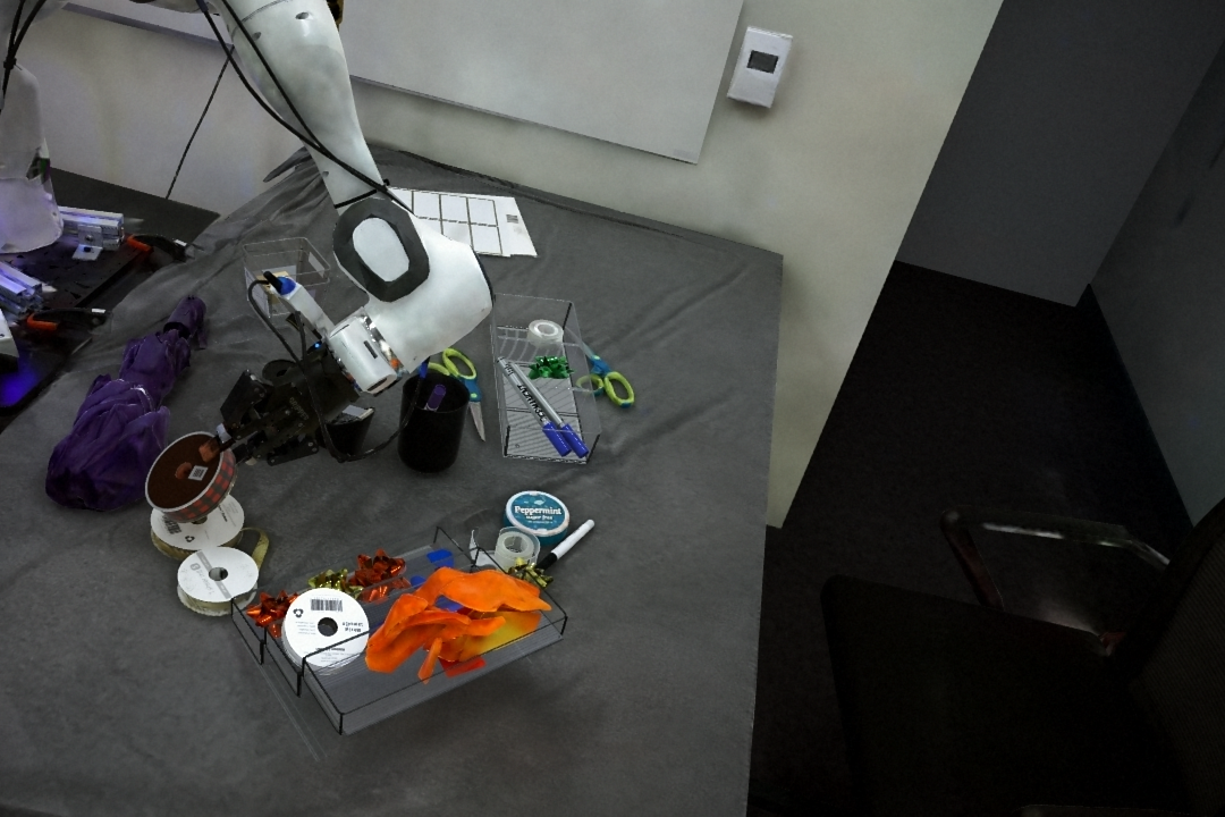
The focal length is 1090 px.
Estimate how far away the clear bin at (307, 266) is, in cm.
151.5
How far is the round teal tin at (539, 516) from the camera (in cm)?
132.1
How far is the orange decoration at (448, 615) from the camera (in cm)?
107.8
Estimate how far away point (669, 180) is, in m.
2.031
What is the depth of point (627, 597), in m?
1.249
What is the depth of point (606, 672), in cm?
115.4
